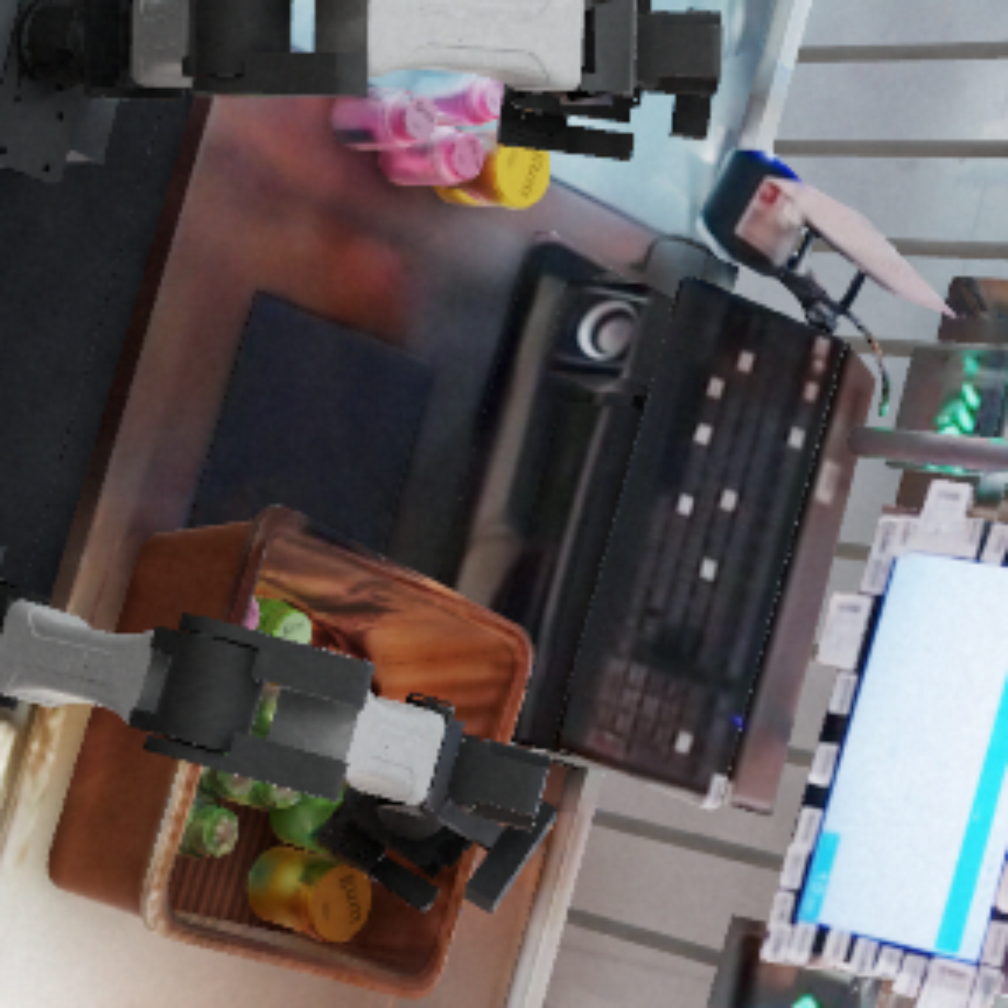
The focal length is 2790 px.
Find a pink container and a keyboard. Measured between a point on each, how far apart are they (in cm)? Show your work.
Pink container: at (362, 120), depth ≈ 222.6 cm
Keyboard: at (687, 505), depth ≈ 224.4 cm
Difference across the image ≈ 40.3 cm
Depth difference = 224.4 − 222.6 = 1.8 cm
Straight-line distance = √(difference across the image² + depth difference²) = √(40.3² + 1.8²) = 40.3 cm
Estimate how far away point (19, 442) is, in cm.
227.7
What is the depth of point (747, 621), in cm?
227.7
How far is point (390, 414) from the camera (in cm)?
233.1
